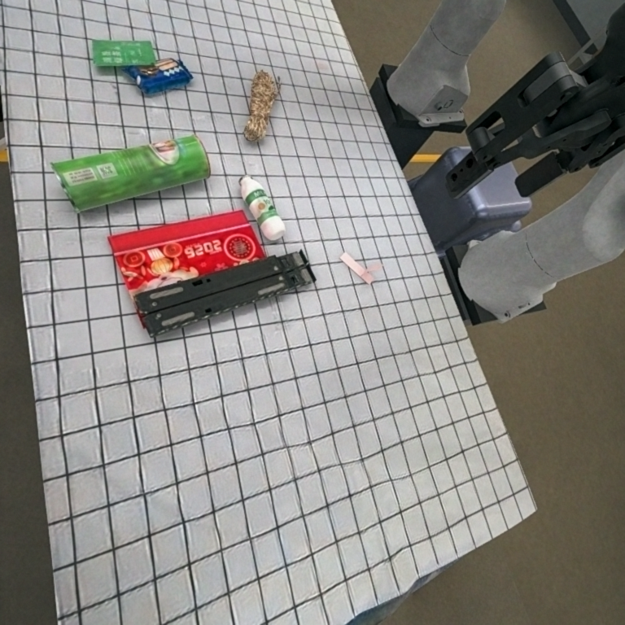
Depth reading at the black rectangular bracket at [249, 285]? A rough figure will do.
I'd estimate 19 inches.
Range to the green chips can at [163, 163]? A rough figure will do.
I'd estimate 19 inches.
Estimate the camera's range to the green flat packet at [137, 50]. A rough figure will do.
Looks like 23 inches.
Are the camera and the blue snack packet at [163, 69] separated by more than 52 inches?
No
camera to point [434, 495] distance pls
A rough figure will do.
Estimated at 20 inches.
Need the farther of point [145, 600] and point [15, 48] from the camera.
point [15, 48]
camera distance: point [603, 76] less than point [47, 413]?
Yes
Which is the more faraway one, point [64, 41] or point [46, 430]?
The more distant is point [64, 41].
